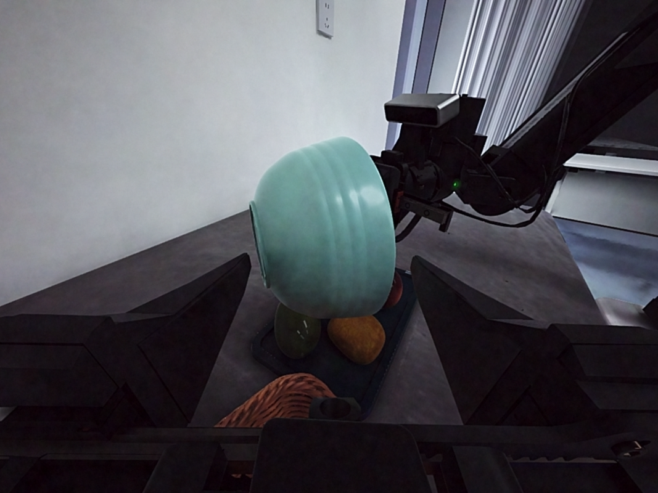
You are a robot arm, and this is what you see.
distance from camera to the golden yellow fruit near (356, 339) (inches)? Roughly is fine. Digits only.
10
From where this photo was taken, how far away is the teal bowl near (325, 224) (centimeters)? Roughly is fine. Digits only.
10
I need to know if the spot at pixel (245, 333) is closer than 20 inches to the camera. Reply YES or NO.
YES
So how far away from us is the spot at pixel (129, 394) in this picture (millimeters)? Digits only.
65
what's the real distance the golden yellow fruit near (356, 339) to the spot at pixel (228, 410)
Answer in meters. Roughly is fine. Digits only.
0.15
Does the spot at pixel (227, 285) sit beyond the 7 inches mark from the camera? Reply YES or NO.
NO
